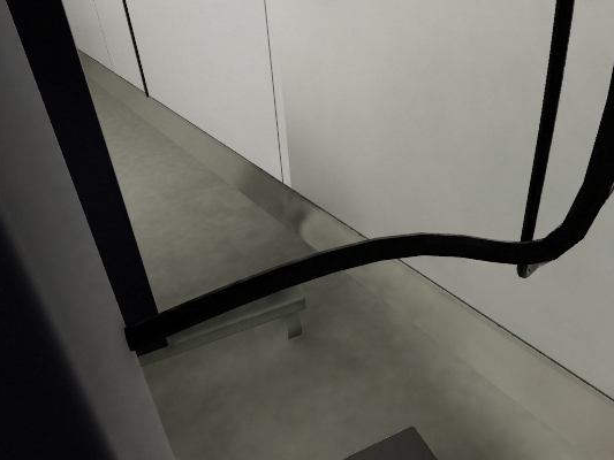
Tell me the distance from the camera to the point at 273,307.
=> ~35.1 inches
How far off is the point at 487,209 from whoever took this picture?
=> ~31.3 inches
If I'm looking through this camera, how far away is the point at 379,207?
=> ~40.9 inches
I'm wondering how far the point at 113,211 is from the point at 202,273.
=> ~20.2 inches
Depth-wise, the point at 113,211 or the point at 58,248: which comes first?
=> The point at 58,248
